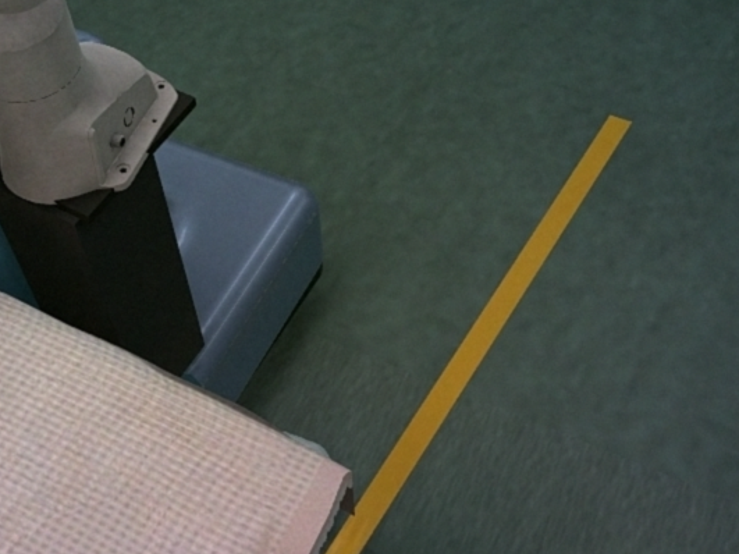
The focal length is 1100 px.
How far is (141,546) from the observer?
0.958 metres

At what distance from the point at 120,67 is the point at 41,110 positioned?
12.8 cm

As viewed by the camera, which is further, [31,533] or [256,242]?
[256,242]

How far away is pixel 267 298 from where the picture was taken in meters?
1.717

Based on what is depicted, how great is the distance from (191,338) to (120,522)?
595mm

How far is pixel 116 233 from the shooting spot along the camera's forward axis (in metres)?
1.260

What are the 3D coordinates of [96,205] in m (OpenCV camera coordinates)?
(-0.296, -0.078, 1.176)

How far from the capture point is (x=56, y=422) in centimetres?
103.2

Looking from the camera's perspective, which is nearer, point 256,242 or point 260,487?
point 260,487

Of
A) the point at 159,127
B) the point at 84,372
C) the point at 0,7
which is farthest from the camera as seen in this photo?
the point at 159,127

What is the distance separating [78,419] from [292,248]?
0.753 m

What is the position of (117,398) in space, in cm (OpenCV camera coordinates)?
(-24.3, 11.8, 104.6)

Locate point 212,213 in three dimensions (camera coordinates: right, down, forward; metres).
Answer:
(-0.253, -0.102, 1.749)

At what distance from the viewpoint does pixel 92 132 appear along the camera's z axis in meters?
1.135

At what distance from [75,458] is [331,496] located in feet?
0.797

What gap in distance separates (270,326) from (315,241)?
0.166 m

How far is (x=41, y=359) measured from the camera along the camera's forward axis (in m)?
1.074

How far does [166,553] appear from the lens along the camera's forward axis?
3.128 ft

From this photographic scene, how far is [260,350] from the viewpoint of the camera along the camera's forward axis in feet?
5.802

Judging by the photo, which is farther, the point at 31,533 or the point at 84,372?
the point at 84,372

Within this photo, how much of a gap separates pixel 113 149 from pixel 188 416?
1.105 ft

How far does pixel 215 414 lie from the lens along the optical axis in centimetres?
103.4

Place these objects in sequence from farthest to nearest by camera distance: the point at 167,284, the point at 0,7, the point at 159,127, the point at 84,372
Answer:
the point at 167,284 > the point at 159,127 > the point at 84,372 > the point at 0,7
